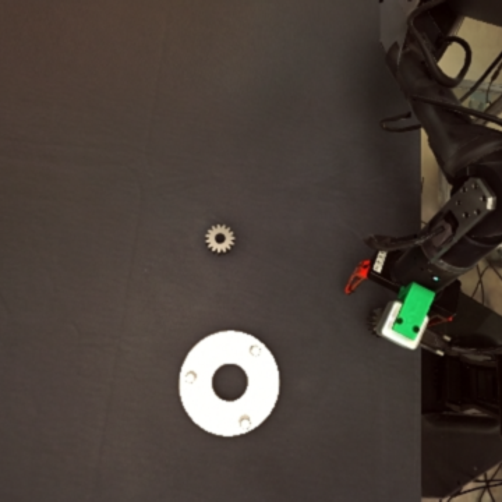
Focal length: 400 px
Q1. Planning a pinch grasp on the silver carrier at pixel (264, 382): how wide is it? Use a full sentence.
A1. The breadth of the silver carrier at pixel (264, 382) is about 135 millimeters.

